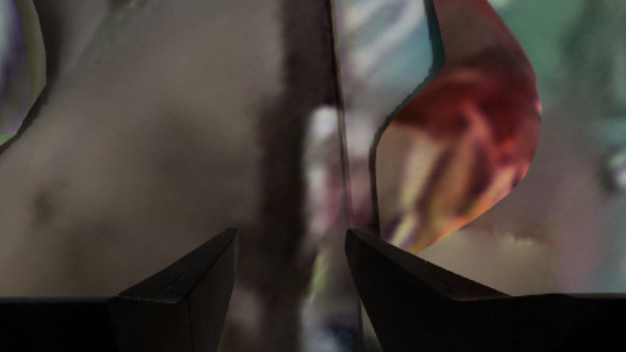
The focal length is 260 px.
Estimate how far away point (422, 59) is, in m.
0.167
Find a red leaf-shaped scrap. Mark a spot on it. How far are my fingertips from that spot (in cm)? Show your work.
Where the fingertips would meet: pixel (292, 242), depth: about 10.8 cm
Red leaf-shaped scrap: pixel (493, 76), depth: about 14.6 cm
Ahead = object depth - fingertip depth = 14.6 - 10.8 = 3.8 cm
Right of the fingertips: about 11.6 cm
Down from the fingertips: about -8.4 cm
Straight-line distance = sqrt(ahead^2 + right^2 + down^2) = sqrt(3.8^2 + 11.6^2 + (-8.4)^2) = 14.8 cm
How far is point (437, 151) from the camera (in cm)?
14.3
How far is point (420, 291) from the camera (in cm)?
6.2
